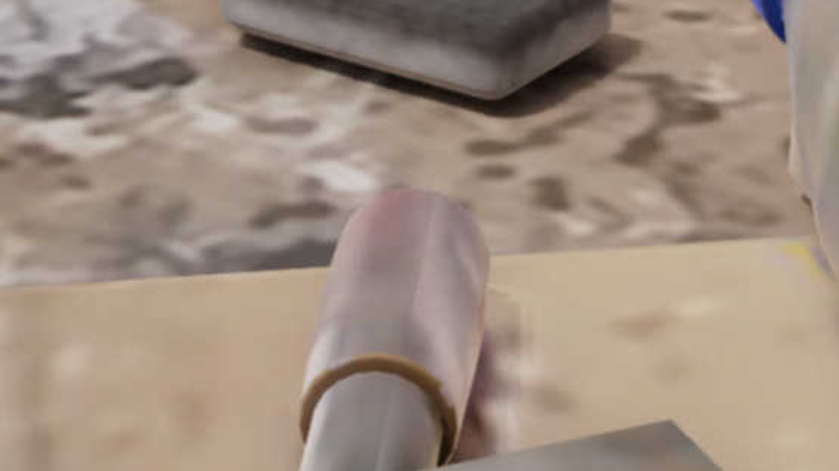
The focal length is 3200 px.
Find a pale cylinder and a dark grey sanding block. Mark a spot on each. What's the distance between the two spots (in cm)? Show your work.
Pale cylinder: pixel (369, 405), depth ≈ 29.5 cm
Dark grey sanding block: pixel (528, 24), depth ≈ 47.6 cm
Difference across the image ≈ 4.5 cm
Depth difference = 47.6 - 29.5 = 18.1 cm
Distance = √(difference across the image² + depth difference²) = √(4.5² + 18.1²) = 18.7 cm
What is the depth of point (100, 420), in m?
0.319
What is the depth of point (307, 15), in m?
0.489
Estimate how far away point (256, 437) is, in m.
0.316
